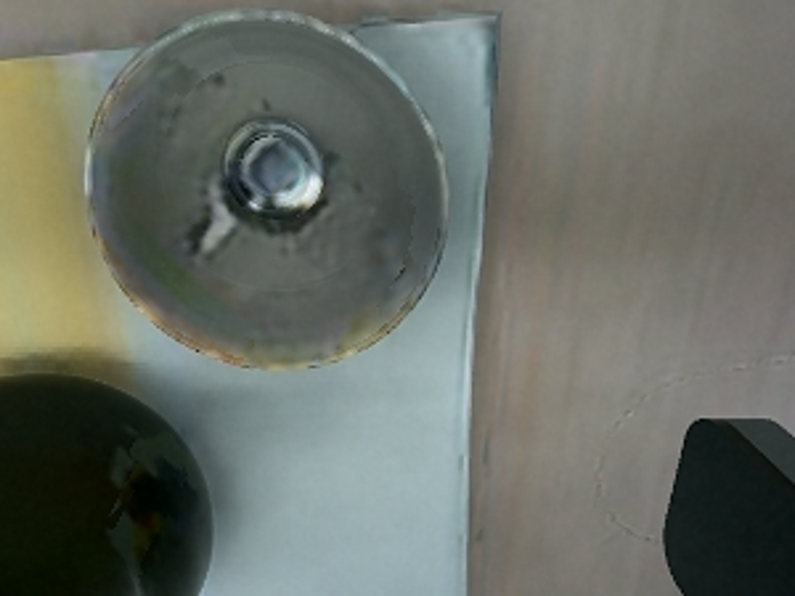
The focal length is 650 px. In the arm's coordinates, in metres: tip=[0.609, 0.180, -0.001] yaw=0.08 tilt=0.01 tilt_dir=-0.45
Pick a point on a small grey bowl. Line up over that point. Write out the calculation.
Small grey bowl: pixel (223, 197)
Going straight down, the gripper lands at: (316, 254)
Error right in the image ≈ -0.022 m
Error up in the image ≈ 0.014 m
Image right, in the arm's axes = (cos(yaw), sin(yaw)) = (cos(0.08), sin(0.08)) = (0.997, 0.080)
Image up, in the arm's axes = (-sin(yaw), cos(yaw)) = (-0.080, 0.997)
Move = error right × image right + error up × image up = -0.022 × (0.997, 0.080) + 0.014 × (-0.080, 0.997) = (-0.023, 0.012) m
New position = tip + move = (0.609, 0.180) + (-0.023, 0.012) = (0.586, 0.192) m
Length of the move = √((-0.023)² + 0.012²) = 0.026 m
Lined up to begin with (within 0.02 m)? 0.026 ≥ 0.02, so no
